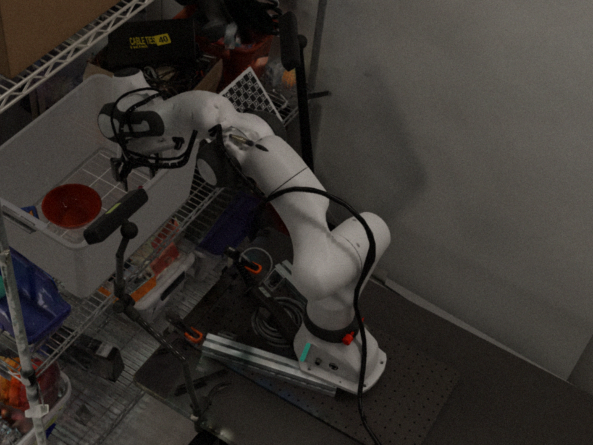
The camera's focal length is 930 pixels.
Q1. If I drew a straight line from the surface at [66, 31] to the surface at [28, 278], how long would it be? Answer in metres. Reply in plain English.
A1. Somewhere around 0.78 metres.

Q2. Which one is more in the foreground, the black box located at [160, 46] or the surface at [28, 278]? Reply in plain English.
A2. Pretty sure it's the surface at [28, 278].

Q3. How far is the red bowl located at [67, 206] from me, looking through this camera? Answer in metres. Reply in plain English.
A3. It's about 2.55 metres away.

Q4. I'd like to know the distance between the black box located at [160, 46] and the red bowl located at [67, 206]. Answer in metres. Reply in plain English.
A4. They're about 0.53 metres apart.

